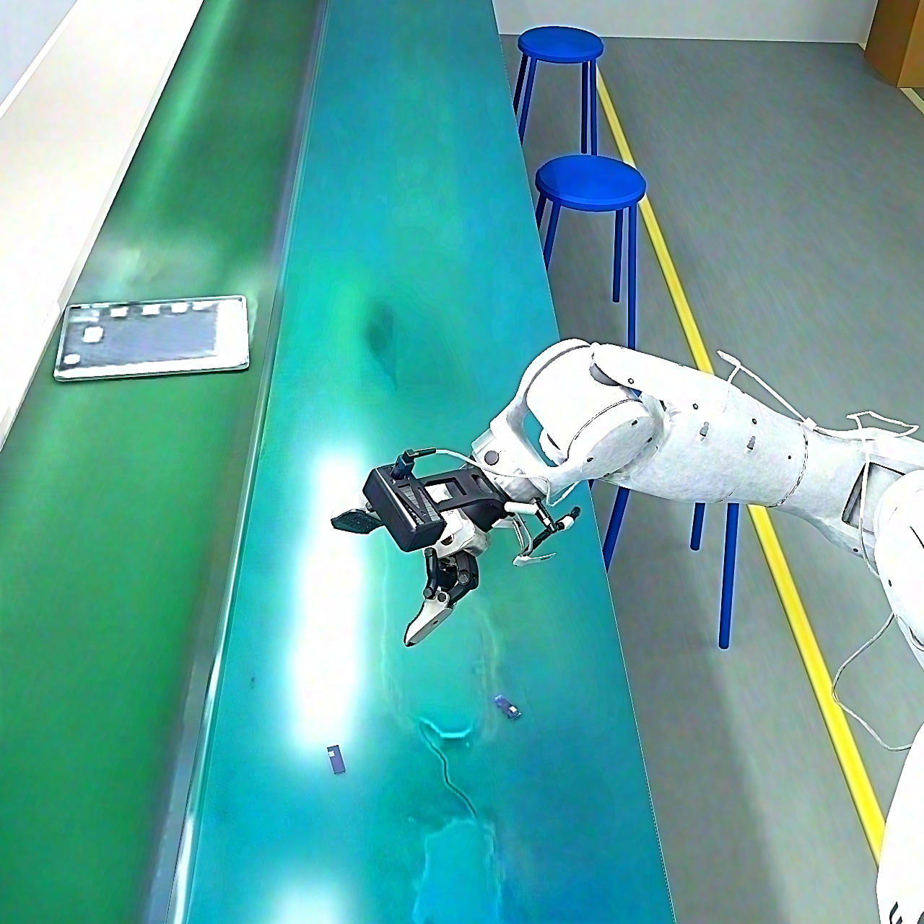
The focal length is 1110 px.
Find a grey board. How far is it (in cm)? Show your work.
Location: (99, 338)
Edges: (59, 343), (247, 332)
Apparent span = √((247 - 59)² + (343 - 332)²) = 188 px
Actual span ≈ 29.4 cm
Depth = focal length · actual span / apparent span = 1110 · 29.4 / 188 = 173.6 cm
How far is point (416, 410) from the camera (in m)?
1.626
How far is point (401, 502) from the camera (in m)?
0.844
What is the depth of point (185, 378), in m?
1.717
